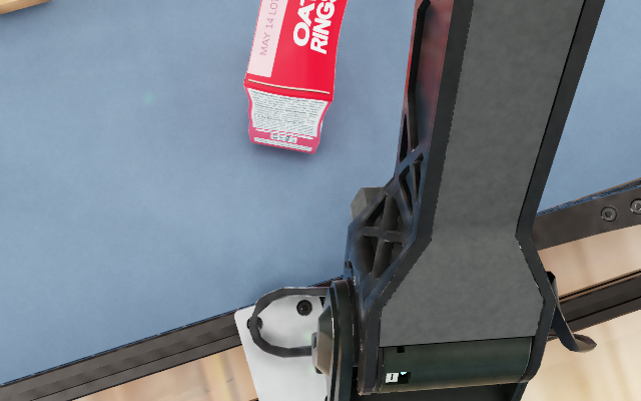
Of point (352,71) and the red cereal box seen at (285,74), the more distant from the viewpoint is point (352,71).
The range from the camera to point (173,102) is 14 inches.
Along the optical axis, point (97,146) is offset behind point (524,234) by 7 inches.
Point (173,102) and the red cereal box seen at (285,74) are 6 inches apart.
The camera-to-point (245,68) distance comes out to 15 inches.
